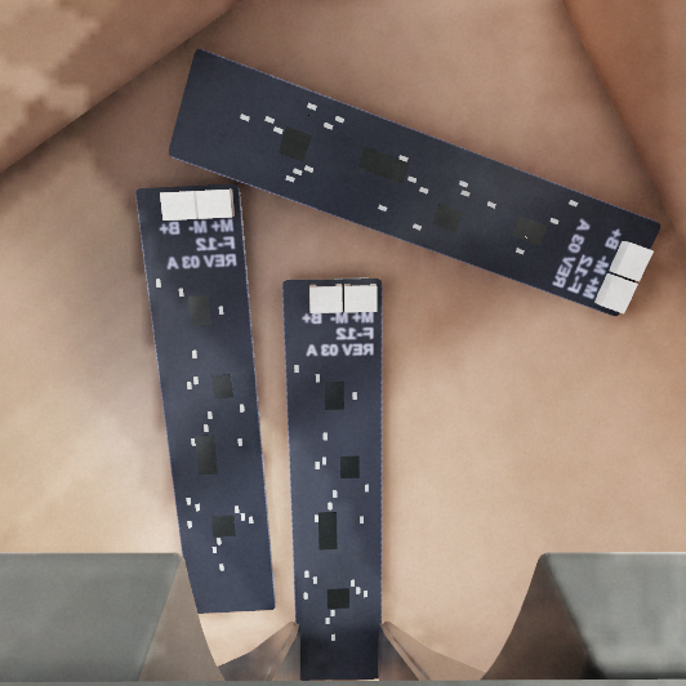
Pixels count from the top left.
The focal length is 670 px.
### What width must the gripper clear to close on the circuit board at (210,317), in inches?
I'd say 0.8 in.

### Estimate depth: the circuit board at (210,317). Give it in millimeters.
I'd estimate 133 mm.

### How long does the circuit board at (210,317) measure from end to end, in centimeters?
It's about 9.3 cm long.

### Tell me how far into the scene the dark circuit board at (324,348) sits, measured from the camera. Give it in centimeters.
Somewhere near 13.5 cm.

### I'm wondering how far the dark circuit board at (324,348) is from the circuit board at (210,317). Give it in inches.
approx 0.9 in

